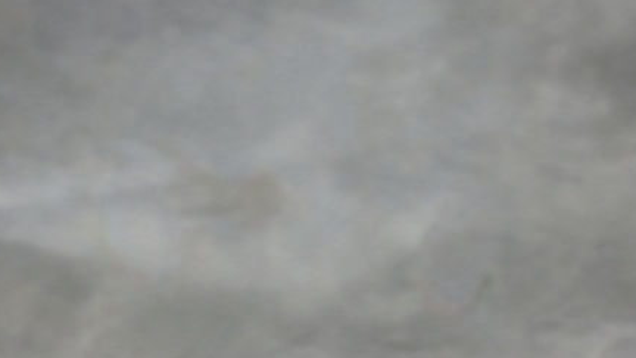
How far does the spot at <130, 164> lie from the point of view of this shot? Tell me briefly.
Roughly 23.1 cm.

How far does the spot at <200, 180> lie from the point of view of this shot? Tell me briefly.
Roughly 23.3 cm.

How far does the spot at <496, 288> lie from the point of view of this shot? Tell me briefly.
Roughly 24.9 cm.

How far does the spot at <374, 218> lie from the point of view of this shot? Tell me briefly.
Roughly 23.9 cm.

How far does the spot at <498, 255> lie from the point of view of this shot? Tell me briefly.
Roughly 24.5 cm.

